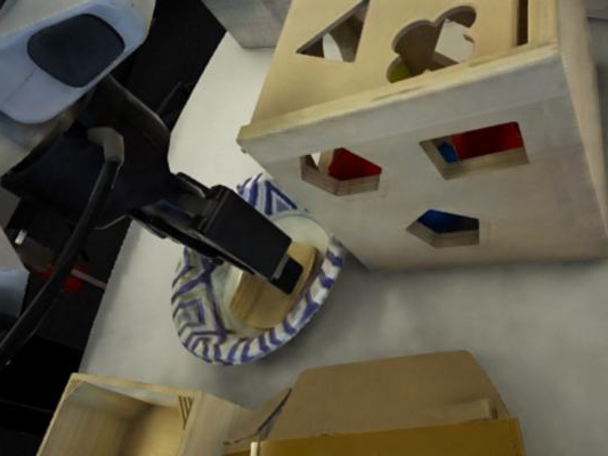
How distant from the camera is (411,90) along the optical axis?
0.598 feet

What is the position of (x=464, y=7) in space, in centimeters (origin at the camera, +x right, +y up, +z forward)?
(6.9, 9.4, 20.9)

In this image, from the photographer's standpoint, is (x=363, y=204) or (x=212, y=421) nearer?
(x=363, y=204)

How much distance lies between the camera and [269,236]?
26.9 cm

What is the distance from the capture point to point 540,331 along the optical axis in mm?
250

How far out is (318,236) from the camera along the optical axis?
369 mm

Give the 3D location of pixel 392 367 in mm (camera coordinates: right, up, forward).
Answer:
(44, -69, 243)

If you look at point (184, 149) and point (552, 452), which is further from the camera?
point (184, 149)

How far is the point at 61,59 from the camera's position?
0.635 feet

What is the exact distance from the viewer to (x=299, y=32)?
0.908 feet

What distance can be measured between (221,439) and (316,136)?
181 mm

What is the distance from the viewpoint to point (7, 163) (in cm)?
21.1

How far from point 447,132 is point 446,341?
132mm

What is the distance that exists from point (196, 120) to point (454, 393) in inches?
17.78

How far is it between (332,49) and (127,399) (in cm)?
36.2

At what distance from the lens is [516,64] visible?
0.160 metres

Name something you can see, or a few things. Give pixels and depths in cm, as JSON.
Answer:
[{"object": "wooden shape sorter cube", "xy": [516, 222], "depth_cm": 23.7}]

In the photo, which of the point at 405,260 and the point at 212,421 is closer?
the point at 212,421
